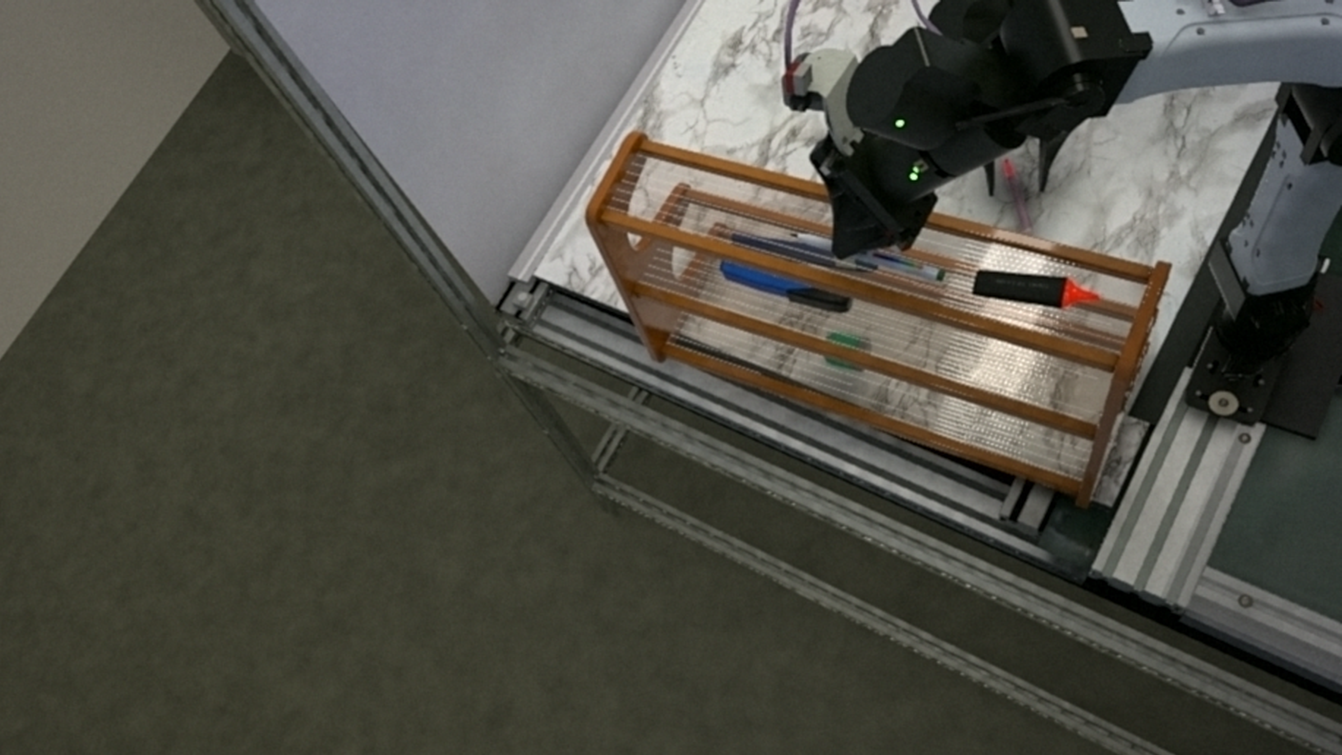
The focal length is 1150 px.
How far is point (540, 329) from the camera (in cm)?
145.7
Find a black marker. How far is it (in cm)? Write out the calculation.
Position in the image: (1035, 294)
Edges: (973, 282), (1098, 296)
Size in the image = sqrt((1098 - 973)^2 + (296 - 282)^2) = 126 px
Physical size ≈ 9.5 cm
Depth = focal length * physical size / size in the image = 1150 * 9.5 / 126 = 86.7 cm
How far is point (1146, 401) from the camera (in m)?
1.17
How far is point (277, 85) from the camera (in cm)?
105.3
